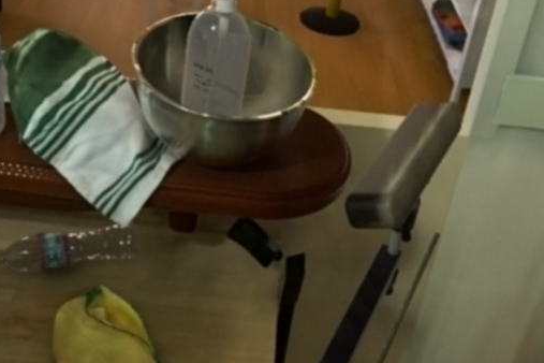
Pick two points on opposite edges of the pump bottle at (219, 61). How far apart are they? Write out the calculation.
Physical size ≈ 8.5 cm
Opposite edges: (185, 57), (248, 65)
Size in the image = √((248 − 185)² + (65 − 57)²) = 64 px
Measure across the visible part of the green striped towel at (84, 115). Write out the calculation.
Physical size ≈ 16.8 cm
Opposite edges: (45, 161), (120, 73)
Size in the image = √((120 − 45)² + (161 − 73)²) = 116 px
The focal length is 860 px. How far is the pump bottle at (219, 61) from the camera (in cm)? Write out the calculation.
Distance = focal length × physical size ÷ size in the image = 860 × 8.5 ÷ 64 = 114.2 cm
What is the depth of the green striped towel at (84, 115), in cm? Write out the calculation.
Distance = focal length × physical size ÷ size in the image = 860 × 16.8 ÷ 116 = 124.6 cm
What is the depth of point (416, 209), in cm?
72.5
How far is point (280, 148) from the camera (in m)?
1.267
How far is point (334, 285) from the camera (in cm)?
164.4
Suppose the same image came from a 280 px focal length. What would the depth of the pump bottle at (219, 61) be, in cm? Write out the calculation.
Distance = focal length × physical size ÷ size in the image = 280 × 8.5 ÷ 64 = 37.2 cm
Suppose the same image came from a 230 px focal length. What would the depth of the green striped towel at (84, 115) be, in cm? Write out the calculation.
Distance = focal length × physical size ÷ size in the image = 230 × 16.8 ÷ 116 = 33.3 cm
